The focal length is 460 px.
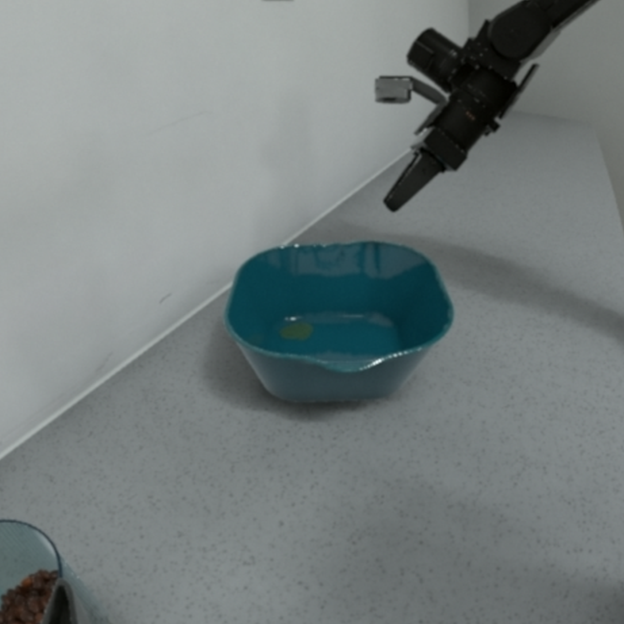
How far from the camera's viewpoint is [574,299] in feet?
1.873

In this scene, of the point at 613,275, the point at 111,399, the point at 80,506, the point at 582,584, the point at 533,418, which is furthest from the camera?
the point at 613,275

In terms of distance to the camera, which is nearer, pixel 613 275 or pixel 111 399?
pixel 111 399

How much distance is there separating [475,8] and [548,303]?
158.2 centimetres

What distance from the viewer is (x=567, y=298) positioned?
575 millimetres

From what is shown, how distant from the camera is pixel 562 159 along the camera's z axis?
1105mm

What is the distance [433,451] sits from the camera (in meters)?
0.397

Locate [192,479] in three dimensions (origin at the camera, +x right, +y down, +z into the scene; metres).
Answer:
(-0.101, 0.150, 0.378)

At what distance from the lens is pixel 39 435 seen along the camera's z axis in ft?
1.335

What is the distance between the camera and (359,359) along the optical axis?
0.502 meters

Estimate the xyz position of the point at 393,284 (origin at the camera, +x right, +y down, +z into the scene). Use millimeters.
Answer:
(97, -31, 540)

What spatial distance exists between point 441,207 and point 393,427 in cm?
54.6

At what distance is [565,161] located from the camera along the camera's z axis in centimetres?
108.4

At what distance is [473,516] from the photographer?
337 mm

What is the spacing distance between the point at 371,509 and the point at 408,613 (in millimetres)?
96

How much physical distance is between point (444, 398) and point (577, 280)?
331 mm

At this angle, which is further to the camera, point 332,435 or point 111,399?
point 111,399
